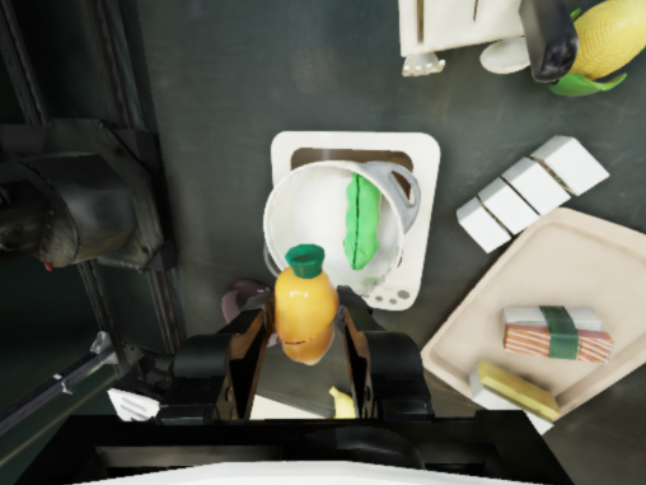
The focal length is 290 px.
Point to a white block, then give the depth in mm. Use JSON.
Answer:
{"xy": [471, 213], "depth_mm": 243}

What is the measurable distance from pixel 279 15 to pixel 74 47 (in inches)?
11.25

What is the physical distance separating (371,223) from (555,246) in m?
0.166

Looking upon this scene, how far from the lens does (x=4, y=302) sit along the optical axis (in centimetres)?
42.7

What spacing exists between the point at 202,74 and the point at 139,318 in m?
0.440

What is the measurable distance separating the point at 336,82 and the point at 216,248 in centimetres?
25.9

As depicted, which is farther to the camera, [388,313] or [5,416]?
[5,416]

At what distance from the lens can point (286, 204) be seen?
26.9cm

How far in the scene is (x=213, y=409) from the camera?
0.097 m

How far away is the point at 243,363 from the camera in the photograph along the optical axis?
149mm

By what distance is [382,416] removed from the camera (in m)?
0.096

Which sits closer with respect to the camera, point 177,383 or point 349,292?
point 177,383

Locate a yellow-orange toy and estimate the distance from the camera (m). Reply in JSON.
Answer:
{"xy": [305, 293], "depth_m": 0.149}

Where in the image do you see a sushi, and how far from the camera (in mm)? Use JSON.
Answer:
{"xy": [525, 337], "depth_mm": 266}

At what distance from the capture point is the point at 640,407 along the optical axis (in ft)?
0.953

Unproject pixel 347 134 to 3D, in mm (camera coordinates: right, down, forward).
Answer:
(22, -94, 256)

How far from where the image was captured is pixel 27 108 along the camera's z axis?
401 mm

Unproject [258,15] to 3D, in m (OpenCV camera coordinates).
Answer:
(-0.061, -0.213, 0.276)

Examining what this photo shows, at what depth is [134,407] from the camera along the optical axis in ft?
0.930

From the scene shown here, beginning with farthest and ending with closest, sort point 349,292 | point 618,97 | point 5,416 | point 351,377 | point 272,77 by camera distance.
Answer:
point 5,416, point 272,77, point 618,97, point 349,292, point 351,377
